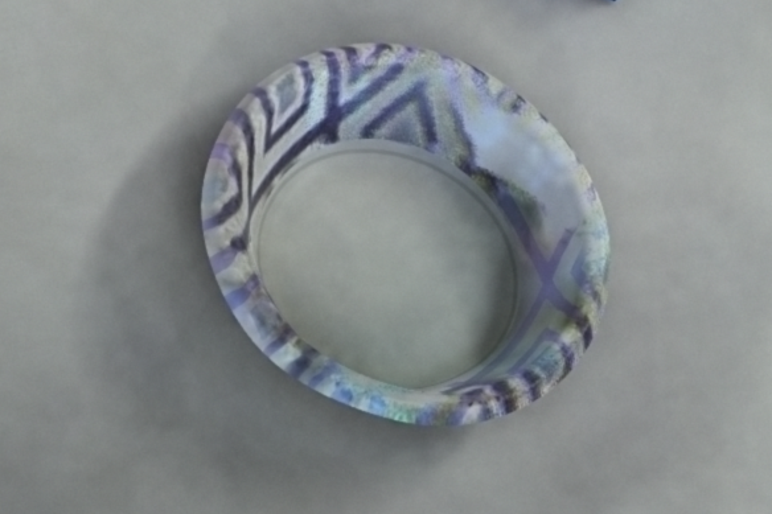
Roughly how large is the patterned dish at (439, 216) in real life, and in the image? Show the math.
True size ≈ 14.9 cm
Edges: (217, 139), (597, 329)
Apparent size = √((597 − 217)² + (329 − 139)²) = 425 px
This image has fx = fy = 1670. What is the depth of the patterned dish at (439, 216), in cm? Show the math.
Depth = focal length × true size / apparent size = 1670 × 14.9 / 425 = 58.5 cm
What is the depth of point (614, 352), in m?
0.632
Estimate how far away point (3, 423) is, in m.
0.544
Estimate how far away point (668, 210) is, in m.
0.669
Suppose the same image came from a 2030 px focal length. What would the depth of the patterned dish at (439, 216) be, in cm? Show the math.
Depth = focal length × true size / apparent size = 2030 × 14.9 / 425 = 71.2 cm
